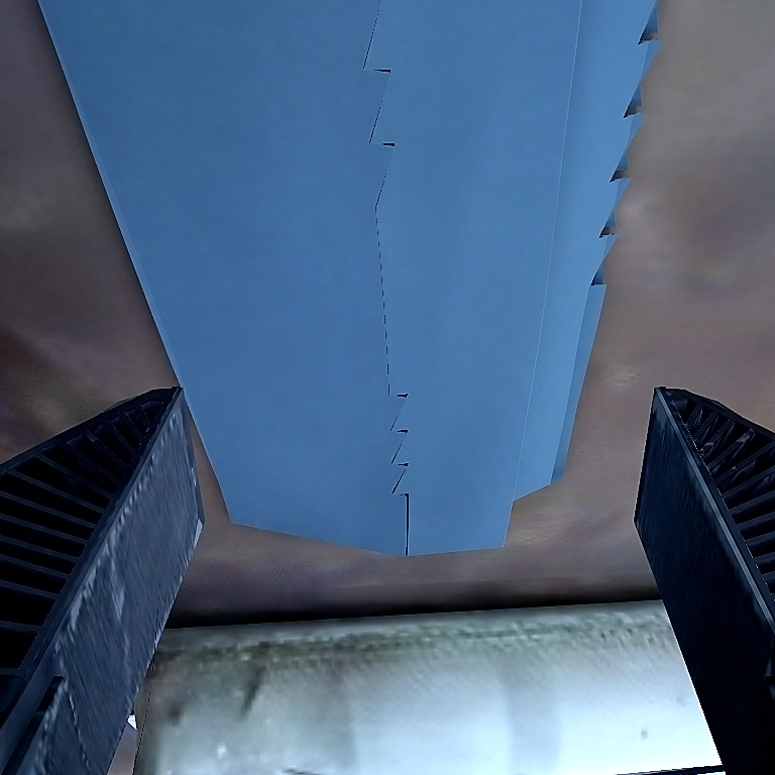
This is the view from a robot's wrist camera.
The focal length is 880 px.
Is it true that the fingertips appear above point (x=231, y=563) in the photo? Yep.
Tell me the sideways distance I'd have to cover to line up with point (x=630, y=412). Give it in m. 0.090 m to the right.
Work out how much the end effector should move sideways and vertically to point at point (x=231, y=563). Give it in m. 0.097 m to the left, then 0.206 m down.
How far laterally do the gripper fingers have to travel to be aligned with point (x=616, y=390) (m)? 0.081 m to the right.
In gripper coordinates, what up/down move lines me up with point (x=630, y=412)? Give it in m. 0.111 m down.
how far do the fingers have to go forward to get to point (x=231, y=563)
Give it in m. 0.218 m.
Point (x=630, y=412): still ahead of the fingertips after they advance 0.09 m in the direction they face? Yep.
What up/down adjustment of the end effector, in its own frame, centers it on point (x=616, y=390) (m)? 0.096 m down.
